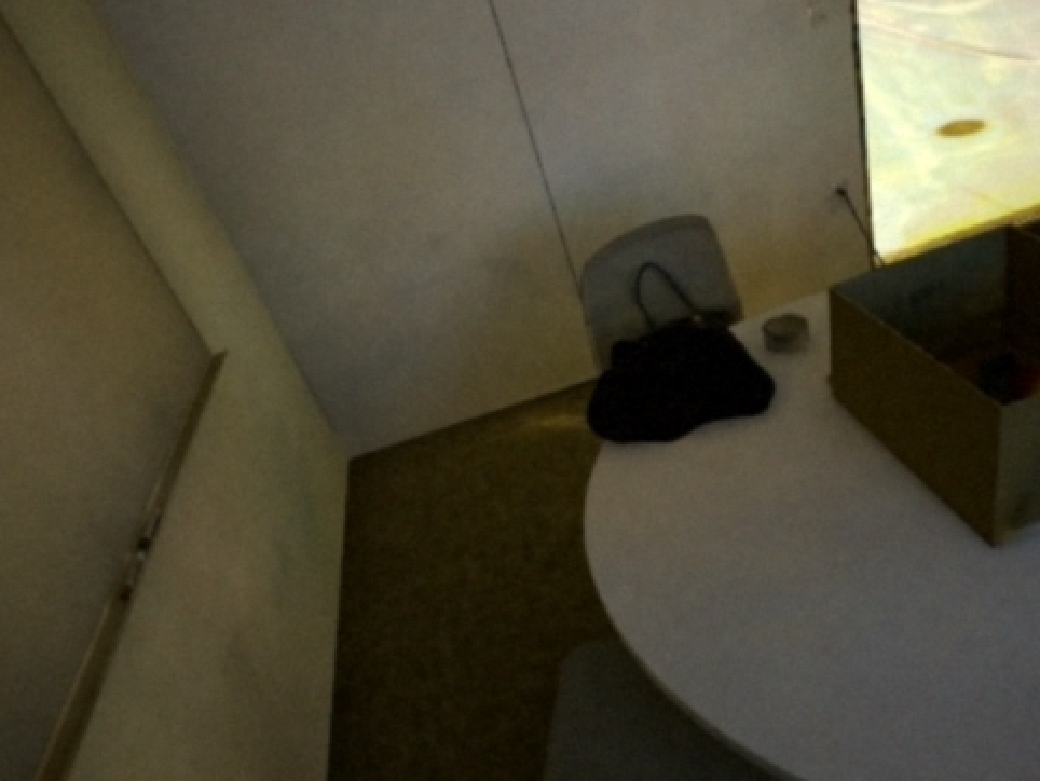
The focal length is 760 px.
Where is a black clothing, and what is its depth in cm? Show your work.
Position in the image: (723, 382)
Edge pixels: (587, 409), (750, 357)
Apparent size = sqrt((750 - 587)^2 + (409 - 357)^2) = 171 px
Actual size ≈ 39.5 cm
Distance = focal length * actual size / apparent size = 760 * 39.5 / 171 = 175.6 cm
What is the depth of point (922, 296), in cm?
150.0
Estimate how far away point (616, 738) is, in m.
1.423
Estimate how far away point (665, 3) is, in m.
2.587
